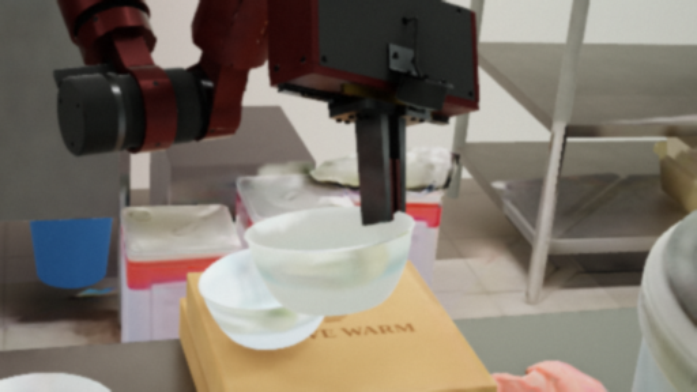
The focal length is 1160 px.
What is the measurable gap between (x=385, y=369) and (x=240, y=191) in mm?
1792

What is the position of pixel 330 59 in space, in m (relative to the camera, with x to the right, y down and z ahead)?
(-0.011, -0.086, 0.724)

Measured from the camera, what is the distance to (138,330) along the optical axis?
2.367 m

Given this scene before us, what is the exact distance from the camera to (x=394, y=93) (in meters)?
0.767

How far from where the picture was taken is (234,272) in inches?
37.45

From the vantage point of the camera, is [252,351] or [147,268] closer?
[252,351]

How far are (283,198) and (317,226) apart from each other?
6.082 feet

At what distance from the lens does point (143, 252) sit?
2.323m

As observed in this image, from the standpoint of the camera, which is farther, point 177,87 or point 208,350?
point 177,87

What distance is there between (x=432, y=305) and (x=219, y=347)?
0.195 metres

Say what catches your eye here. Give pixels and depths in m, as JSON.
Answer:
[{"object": "small white bowl", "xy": [313, 255], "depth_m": 0.686}]

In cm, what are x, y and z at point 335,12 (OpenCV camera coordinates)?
(-0.8, -11.6, 73.3)

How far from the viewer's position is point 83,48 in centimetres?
99.1

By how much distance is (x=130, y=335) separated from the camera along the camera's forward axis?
2378 millimetres

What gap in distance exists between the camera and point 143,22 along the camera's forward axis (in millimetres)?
997

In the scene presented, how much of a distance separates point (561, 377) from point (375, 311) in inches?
6.72

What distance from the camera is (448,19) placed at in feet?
2.659

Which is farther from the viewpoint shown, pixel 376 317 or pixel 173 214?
pixel 173 214
